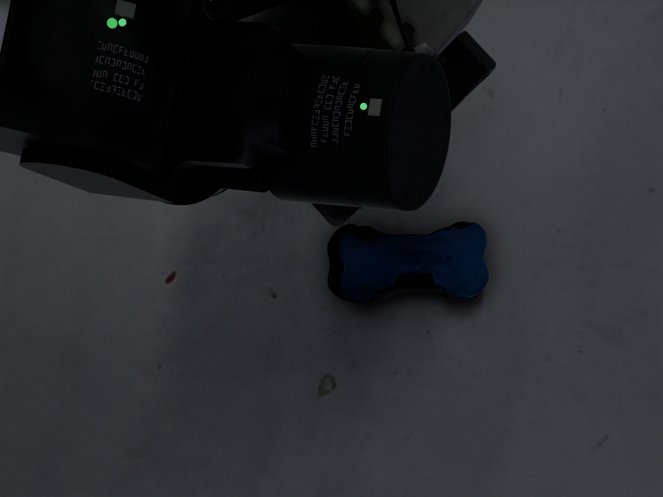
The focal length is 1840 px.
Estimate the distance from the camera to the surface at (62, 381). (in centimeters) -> The surface at (62, 381) sits about 93.4 centimeters away.
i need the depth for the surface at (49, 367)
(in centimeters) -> Somewhere near 93.6 centimeters.
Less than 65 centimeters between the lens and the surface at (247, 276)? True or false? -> False
